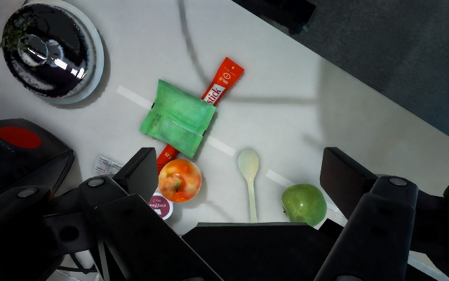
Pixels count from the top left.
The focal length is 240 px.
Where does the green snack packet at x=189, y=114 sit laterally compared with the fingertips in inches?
Left: 2.5 in

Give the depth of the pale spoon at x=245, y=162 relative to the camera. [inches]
16.2 in

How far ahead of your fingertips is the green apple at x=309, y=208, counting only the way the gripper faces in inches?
7.0 in

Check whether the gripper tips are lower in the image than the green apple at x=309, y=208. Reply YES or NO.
NO

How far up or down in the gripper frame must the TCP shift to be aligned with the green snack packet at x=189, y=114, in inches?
Down: 1.0 in

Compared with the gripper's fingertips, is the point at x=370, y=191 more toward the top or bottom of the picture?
Bottom

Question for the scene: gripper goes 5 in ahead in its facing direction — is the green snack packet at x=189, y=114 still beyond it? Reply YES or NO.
YES

